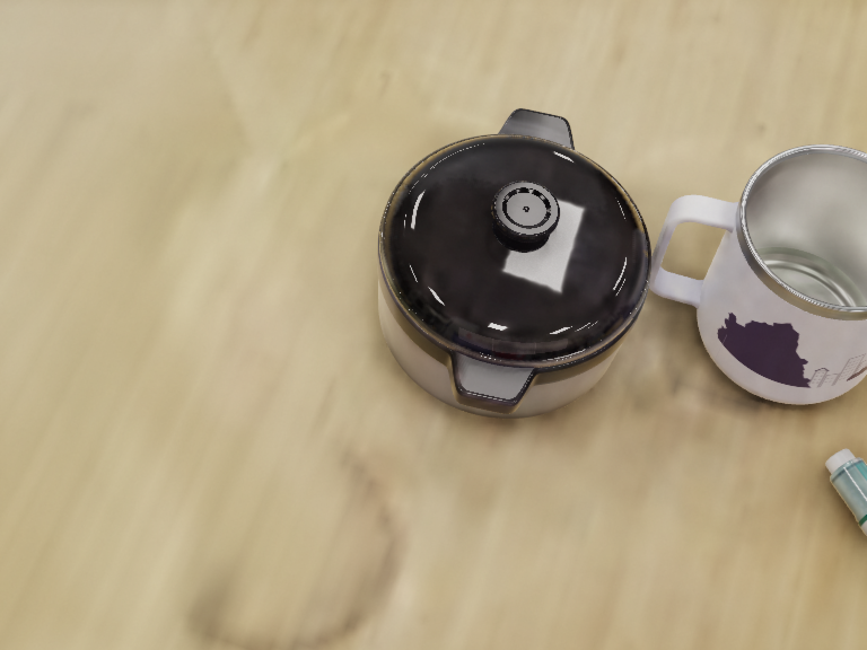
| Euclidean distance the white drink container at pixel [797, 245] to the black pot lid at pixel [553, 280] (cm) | 15.7 |
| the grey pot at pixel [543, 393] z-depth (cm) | 79.3 |
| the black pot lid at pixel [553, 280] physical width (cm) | 12.3 |
